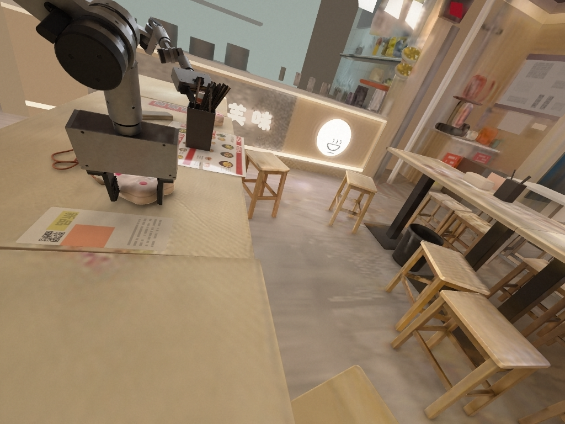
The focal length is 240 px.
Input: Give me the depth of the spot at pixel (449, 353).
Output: roughly 134.1 centimeters
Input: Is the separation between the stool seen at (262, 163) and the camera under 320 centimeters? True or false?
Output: true
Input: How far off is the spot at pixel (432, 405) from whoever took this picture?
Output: roughly 101.4 centimeters
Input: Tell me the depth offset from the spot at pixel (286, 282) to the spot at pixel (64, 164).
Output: roughly -90.0 centimeters
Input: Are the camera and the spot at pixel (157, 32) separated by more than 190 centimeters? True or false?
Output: false
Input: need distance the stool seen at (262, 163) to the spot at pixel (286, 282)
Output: roughly 84.1 centimeters
